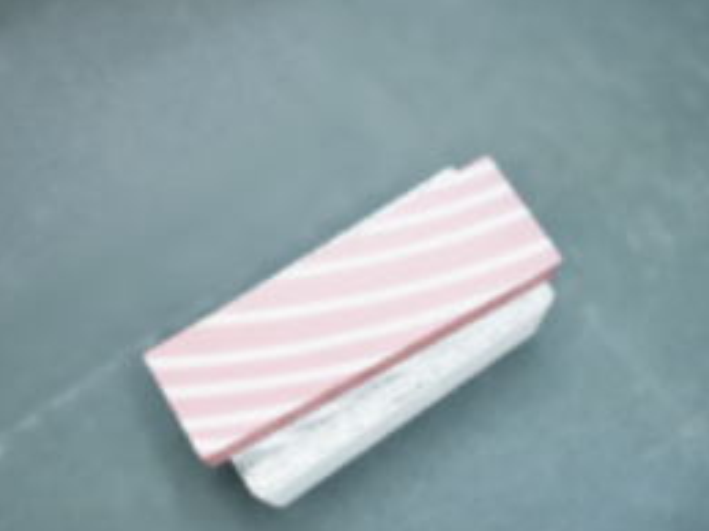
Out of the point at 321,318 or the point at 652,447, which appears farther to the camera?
the point at 652,447

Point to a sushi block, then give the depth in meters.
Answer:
(297, 461), 0.145 meters

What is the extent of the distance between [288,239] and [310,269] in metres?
0.041

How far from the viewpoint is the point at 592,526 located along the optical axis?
15.9 cm

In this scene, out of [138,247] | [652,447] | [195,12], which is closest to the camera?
[652,447]

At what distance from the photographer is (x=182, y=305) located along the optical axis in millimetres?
182

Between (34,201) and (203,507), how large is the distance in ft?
0.278

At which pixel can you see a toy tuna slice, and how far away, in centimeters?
[313,321], 14.3 centimeters

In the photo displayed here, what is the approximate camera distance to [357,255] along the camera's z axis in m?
0.147

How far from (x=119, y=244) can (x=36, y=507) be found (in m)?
0.060

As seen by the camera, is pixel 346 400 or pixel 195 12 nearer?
pixel 346 400

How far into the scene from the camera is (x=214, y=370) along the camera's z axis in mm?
140

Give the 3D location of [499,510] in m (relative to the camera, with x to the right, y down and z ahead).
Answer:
(0.030, 0.051, 0.161)

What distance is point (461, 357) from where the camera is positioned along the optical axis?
151 millimetres

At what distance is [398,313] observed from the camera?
143mm

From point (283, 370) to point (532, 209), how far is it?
3.11 inches

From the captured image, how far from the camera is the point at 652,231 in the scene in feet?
0.598

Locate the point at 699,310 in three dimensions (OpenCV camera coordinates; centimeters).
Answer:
(7.9, 1.0, 17.5)

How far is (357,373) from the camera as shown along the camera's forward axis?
13.9cm
